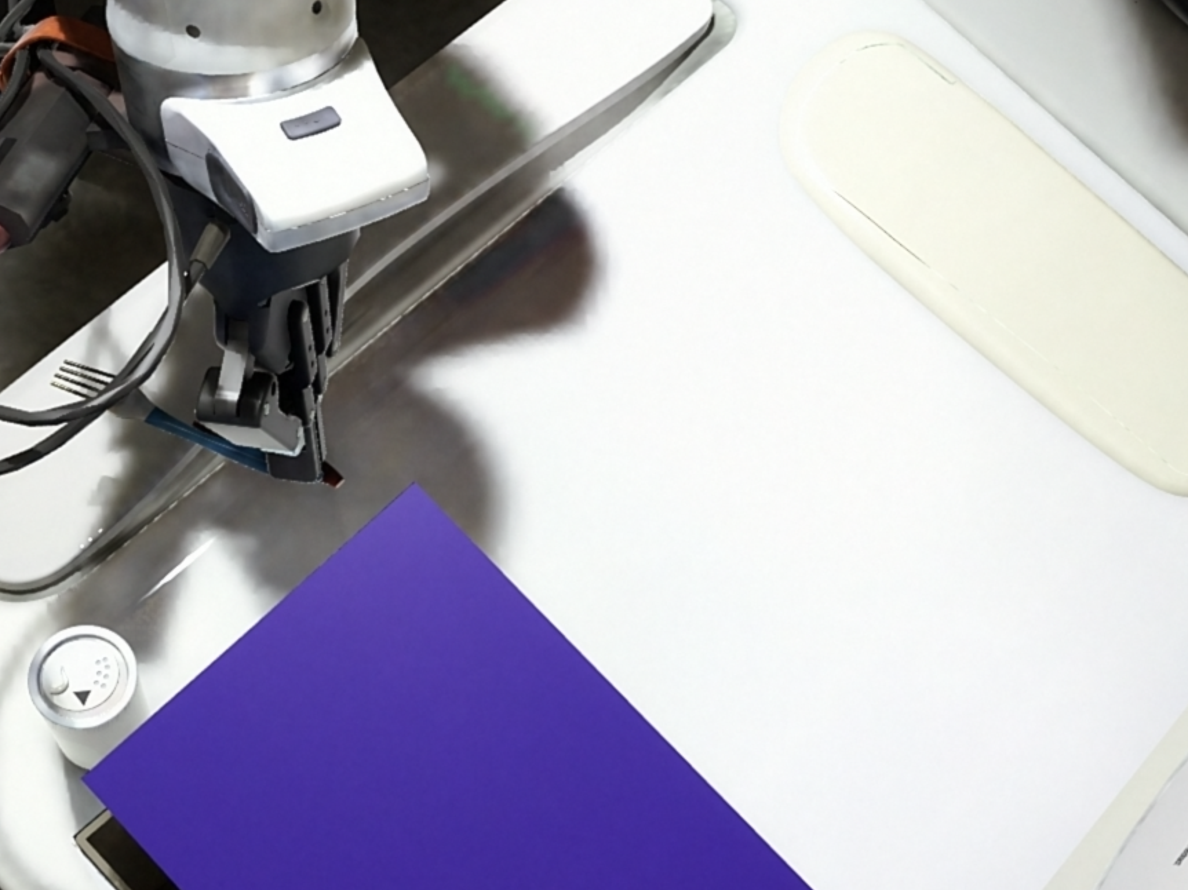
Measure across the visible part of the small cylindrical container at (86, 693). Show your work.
Real span ≈ 4.1 cm
Endpoints: (44, 719), (136, 663)
Span in the image = √((136 - 44)² + (719 - 663)²) = 108 px
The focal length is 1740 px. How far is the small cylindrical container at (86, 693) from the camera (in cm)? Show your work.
Distance = focal length × real span / span in the image = 1740 × 4.1 / 108 = 66.1 cm
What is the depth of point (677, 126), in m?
0.951
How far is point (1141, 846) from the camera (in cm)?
80.6
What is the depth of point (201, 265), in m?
0.613
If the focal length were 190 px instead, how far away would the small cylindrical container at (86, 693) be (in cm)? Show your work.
Distance = focal length × real span / span in the image = 190 × 4.1 / 108 = 7.2 cm
